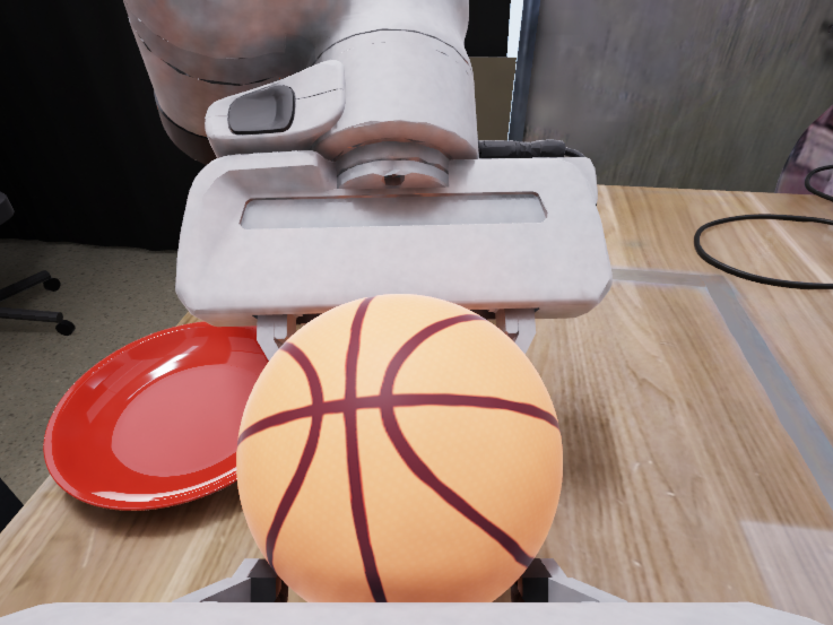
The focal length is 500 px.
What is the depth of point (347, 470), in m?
0.131
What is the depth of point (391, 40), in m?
0.221
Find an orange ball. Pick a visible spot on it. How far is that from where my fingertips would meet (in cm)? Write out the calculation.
Where the fingertips would meet: at (399, 577), depth ≈ 17.7 cm
Orange ball: at (423, 402), depth ≈ 13.5 cm
Forward = object depth - fingertip depth = 13.5 - 17.7 = -4.2 cm
Right of the fingertips ≈ 0.6 cm
Down from the fingertips ≈ -6.9 cm
Total distance = √(forward² + right² + down²) = √((-4.2)² + 0.6² + (-6.9)²) = 8.1 cm
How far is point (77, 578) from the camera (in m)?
0.256
